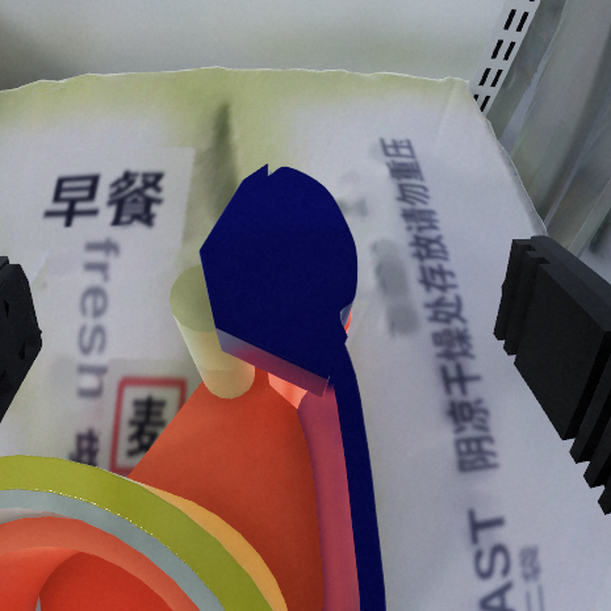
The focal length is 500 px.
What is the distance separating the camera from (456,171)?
0.22 meters

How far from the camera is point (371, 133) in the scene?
225 millimetres

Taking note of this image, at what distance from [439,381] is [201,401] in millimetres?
81

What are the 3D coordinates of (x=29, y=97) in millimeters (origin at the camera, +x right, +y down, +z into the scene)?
(-133, -100, 204)

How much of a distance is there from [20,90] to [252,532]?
22.6 cm

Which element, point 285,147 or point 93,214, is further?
point 285,147

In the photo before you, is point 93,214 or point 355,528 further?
point 93,214

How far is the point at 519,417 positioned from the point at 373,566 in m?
0.12

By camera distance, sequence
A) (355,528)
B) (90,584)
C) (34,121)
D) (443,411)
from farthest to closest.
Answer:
(34,121) > (443,411) > (90,584) > (355,528)

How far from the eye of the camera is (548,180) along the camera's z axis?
1.313 ft

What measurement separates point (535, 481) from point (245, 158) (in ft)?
0.55

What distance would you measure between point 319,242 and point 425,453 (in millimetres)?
95

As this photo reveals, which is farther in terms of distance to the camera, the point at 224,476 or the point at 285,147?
the point at 285,147

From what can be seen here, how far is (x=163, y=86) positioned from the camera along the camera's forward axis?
218 mm

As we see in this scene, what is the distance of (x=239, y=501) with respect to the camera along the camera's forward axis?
139mm

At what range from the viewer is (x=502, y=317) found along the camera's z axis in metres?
0.07

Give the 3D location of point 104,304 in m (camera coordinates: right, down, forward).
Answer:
(-0.070, 0.000, 0.166)

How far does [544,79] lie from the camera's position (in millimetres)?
359

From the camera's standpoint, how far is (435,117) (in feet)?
0.79

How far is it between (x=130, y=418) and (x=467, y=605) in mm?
124

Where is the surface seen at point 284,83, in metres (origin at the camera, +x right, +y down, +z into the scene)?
(-0.009, -0.109, 0.232)

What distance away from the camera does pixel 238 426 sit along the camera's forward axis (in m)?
0.15

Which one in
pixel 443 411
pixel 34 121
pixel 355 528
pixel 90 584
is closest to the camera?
pixel 355 528
